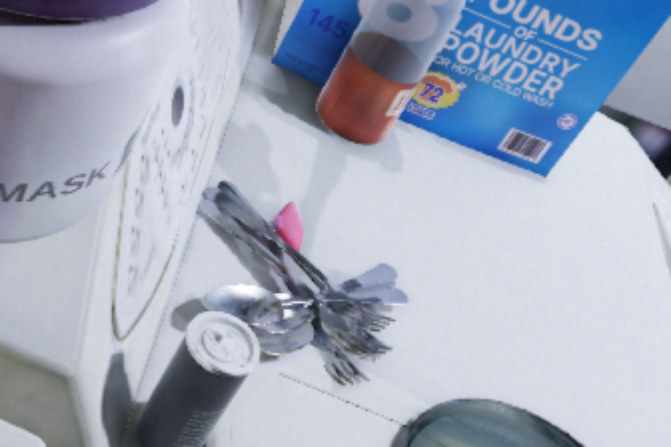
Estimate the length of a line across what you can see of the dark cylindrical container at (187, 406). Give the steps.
Actual size ≈ 4.1 cm
Edges: (154, 387), (216, 424)
Apparent size = √((216 − 154)² + (424 − 387)²) = 72 px
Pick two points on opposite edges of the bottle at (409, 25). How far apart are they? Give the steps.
Actual size ≈ 6.6 cm
Edges: (371, 3), (441, 44)
Apparent size = √((441 − 371)² + (44 − 3)²) = 81 px
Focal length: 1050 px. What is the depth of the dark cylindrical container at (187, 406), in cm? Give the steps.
Distance from the camera = focal length × actual size / apparent size = 1050 × 4.1 / 72 = 59.8 cm
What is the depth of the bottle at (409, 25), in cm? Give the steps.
Distance from the camera = focal length × actual size / apparent size = 1050 × 6.6 / 81 = 85.6 cm
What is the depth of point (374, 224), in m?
0.850
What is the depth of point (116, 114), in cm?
26.2
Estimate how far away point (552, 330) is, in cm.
82.7
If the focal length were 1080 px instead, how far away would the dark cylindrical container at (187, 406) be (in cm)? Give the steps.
Distance from the camera = focal length × actual size / apparent size = 1080 × 4.1 / 72 = 61.5 cm
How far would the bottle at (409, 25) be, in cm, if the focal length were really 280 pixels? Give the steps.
Distance from the camera = focal length × actual size / apparent size = 280 × 6.6 / 81 = 22.8 cm
